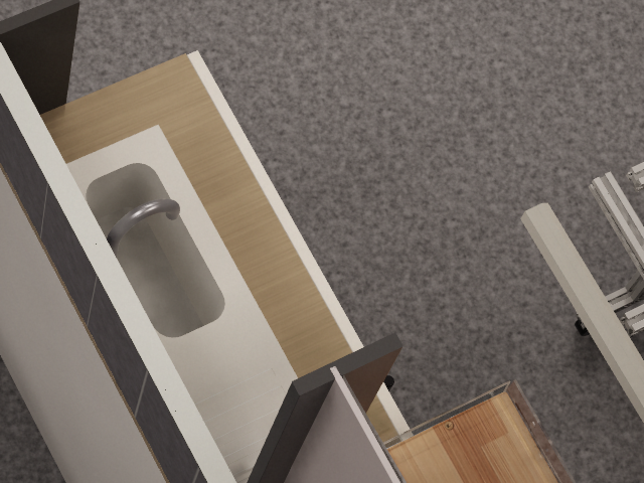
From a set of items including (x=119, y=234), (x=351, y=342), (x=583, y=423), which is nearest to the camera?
(x=119, y=234)

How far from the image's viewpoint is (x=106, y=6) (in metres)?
2.999

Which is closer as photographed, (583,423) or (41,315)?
(41,315)

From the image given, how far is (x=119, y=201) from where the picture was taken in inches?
92.29

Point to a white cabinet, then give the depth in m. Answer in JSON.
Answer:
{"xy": [319, 281], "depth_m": 2.389}

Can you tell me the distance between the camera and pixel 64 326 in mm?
2427

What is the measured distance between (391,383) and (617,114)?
768 mm

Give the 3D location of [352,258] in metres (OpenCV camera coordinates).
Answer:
(0.036, 0.020, 2.927)

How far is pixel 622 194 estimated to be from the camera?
2.338 meters

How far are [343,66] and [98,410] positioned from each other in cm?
73.0

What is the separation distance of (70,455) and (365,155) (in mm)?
557

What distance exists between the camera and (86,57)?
2.970m

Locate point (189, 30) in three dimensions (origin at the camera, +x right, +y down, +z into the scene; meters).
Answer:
(-0.161, -0.257, 3.005)

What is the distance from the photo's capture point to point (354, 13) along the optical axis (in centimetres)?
304.8

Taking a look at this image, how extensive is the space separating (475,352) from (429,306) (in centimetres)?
7.8

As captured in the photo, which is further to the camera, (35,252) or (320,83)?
(320,83)

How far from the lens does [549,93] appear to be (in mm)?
3049

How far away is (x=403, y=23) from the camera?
10.017 feet
